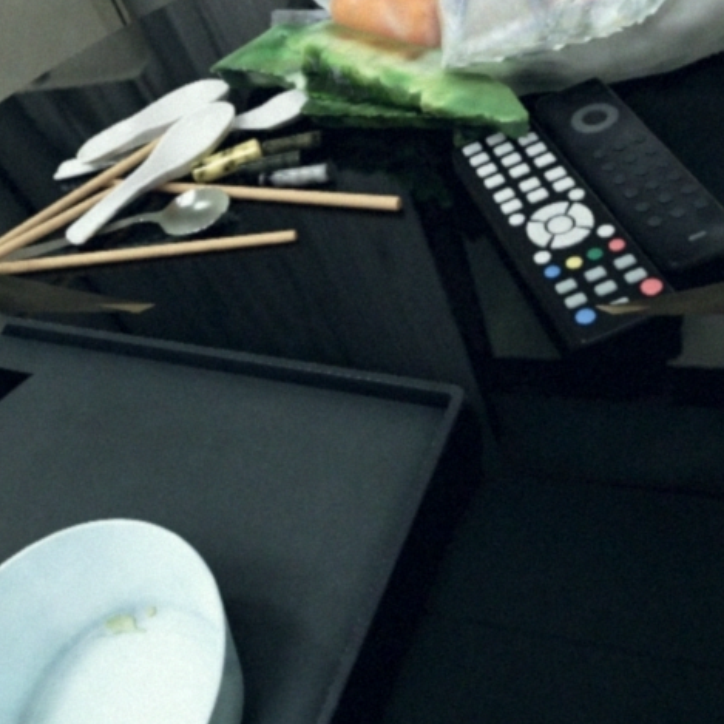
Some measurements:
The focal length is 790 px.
Looking through the camera, the plain black remote control seen at [636, 202] is about 36.9 cm away.
Looking through the camera, the battery seen at [311, 178] is about 47.7 cm away.
The spot at [317, 621] lies at roughly 28.9 cm from the camera.
From the plain black remote control seen at [636, 202] to the wooden chopstick seen at [257, 193] it is 22.6 cm.
The camera's distance to the spot at [442, 531] comes out to 30.5 cm.
Looking through the camera, the wooden chopstick seen at [257, 193] is about 48.4 cm away.
The orange cylinder seen at [383, 0] is at a depth of 48.3 cm.
The distance between the lens and the spot at [629, 624] is 26.1 cm.
